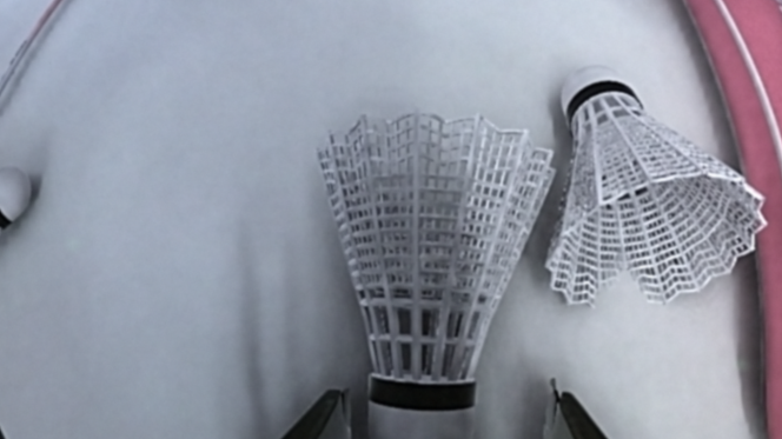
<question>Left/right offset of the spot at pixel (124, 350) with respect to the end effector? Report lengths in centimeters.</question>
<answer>Left 11.3 cm</answer>
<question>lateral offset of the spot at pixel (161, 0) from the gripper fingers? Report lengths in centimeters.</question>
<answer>Left 18.5 cm</answer>
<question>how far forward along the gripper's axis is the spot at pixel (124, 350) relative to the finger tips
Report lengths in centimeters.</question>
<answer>1.6 cm</answer>
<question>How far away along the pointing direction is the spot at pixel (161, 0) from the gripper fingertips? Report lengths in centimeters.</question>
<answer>18.5 cm</answer>
